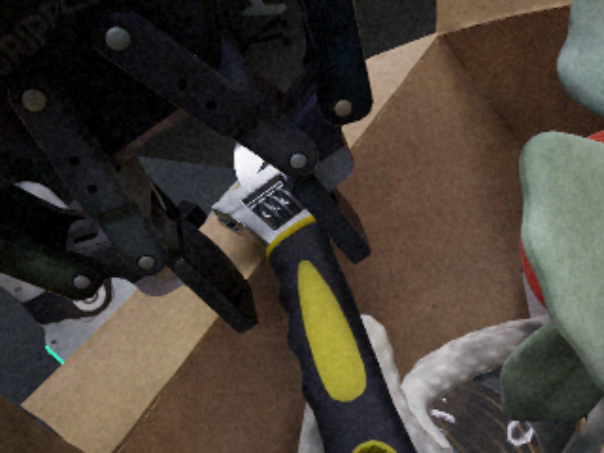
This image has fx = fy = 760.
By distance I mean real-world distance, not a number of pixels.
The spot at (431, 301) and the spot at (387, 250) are 3 cm apart.
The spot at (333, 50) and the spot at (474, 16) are 16 cm apart.
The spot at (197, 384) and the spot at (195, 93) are 12 cm apart.
